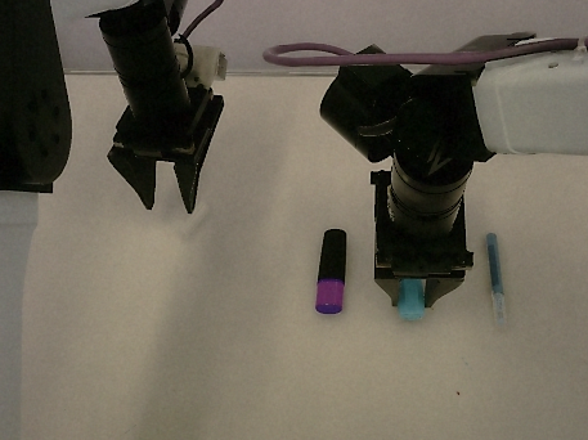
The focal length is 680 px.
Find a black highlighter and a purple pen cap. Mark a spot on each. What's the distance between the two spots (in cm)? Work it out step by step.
Black highlighter: pixel (328, 261), depth ≈ 68.1 cm
Purple pen cap: pixel (324, 301), depth ≈ 64.4 cm
Offset across the image ≈ 3.6 cm
Depth offset = 68.1 - 64.4 = 3.7 cm
Total distance = sqrt(offset across the image^2 + depth offset^2) = sqrt(3.6^2 + 3.7^2) = 5.2 cm
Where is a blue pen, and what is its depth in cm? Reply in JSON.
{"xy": [493, 243], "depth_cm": 69.5}
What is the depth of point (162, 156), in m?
0.648
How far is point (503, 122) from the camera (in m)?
0.384
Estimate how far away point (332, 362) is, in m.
0.615
